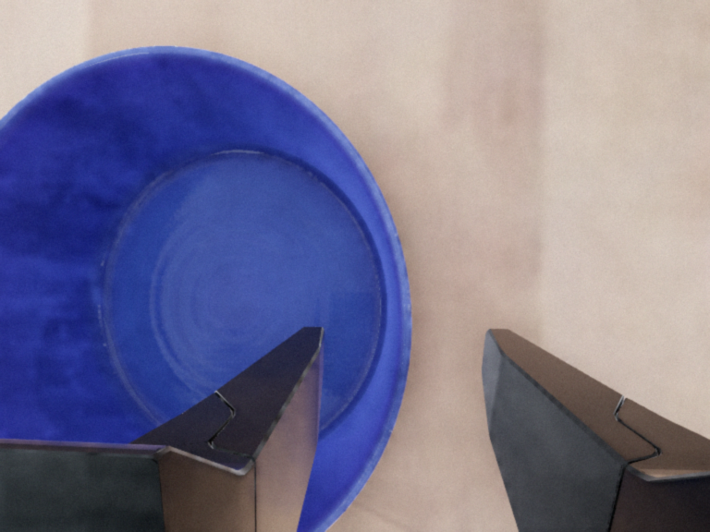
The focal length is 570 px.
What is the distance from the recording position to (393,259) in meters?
0.113

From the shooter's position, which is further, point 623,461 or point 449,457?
point 449,457

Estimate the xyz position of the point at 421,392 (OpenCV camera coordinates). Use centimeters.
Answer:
(1.8, 3.5, 15.7)

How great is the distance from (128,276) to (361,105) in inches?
3.47

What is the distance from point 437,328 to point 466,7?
0.284 feet

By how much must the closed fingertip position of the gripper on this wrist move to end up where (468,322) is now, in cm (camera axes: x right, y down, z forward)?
(2.1, -0.2, 4.0)

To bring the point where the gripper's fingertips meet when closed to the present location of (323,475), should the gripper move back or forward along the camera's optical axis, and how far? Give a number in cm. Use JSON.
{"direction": "forward", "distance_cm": 1.9}

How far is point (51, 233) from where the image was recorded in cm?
16.0

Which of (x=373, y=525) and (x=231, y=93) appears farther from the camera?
(x=373, y=525)

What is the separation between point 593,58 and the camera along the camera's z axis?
0.477 ft

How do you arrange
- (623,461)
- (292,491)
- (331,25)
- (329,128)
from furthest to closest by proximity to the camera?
(331,25) → (329,128) → (292,491) → (623,461)

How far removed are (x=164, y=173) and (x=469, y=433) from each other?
0.380 feet

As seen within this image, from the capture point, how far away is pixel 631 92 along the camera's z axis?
0.469ft

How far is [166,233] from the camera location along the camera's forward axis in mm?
173

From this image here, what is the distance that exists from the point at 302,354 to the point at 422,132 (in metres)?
0.085

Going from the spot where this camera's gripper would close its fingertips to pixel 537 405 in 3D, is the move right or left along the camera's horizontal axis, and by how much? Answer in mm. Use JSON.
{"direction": "right", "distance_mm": 17}

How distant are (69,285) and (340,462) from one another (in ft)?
0.322

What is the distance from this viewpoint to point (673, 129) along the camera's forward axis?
14.1 centimetres

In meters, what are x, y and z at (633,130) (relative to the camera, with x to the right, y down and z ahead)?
(0.070, -0.034, 0.143)

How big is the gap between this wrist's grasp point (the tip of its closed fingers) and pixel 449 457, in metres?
0.057

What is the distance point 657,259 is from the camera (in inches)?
5.58

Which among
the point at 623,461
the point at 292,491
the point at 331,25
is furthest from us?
the point at 331,25

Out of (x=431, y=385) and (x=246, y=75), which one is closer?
(x=246, y=75)

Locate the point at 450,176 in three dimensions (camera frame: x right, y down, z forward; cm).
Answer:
(2.6, -2.4, 15.5)

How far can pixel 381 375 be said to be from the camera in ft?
0.434

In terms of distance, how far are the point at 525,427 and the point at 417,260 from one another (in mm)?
76

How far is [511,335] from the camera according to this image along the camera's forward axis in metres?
0.104
